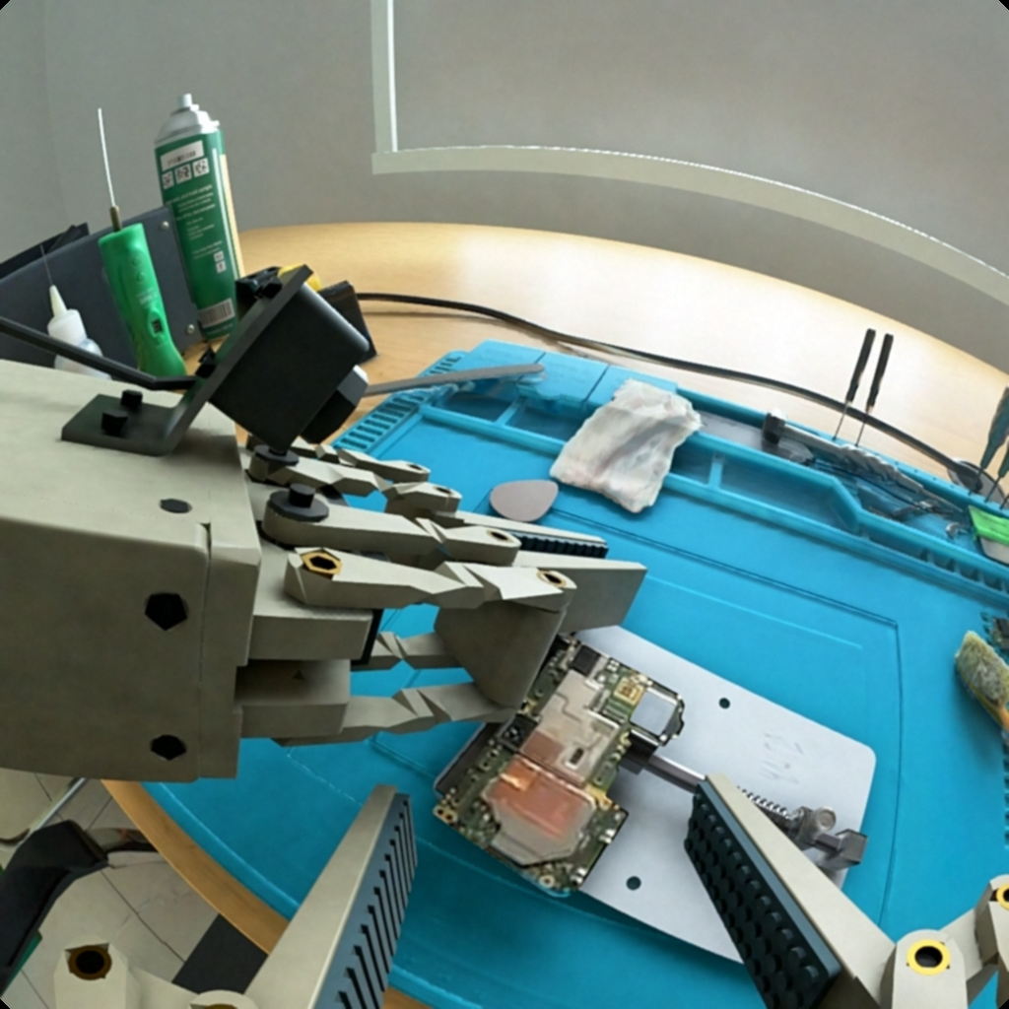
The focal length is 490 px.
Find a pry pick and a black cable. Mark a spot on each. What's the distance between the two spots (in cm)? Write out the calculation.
Pry pick: pixel (532, 503), depth ≈ 20.6 cm
Black cable: pixel (539, 329), depth ≈ 35.1 cm
Gap in the image plane ≈ 13.2 cm
Depth gap = 35.1 − 20.6 = 14.5 cm
Straight-line distance = √(gap in the image plane² + depth gap²) = √(13.2² + 14.5²) = 19.6 cm
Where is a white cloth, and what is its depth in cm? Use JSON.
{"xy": [605, 445], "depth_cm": 22.7}
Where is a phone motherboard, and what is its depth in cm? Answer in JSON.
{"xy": [505, 804], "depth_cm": 10.0}
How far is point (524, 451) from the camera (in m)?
0.24
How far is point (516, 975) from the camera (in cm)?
8.1
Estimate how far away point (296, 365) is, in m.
0.07
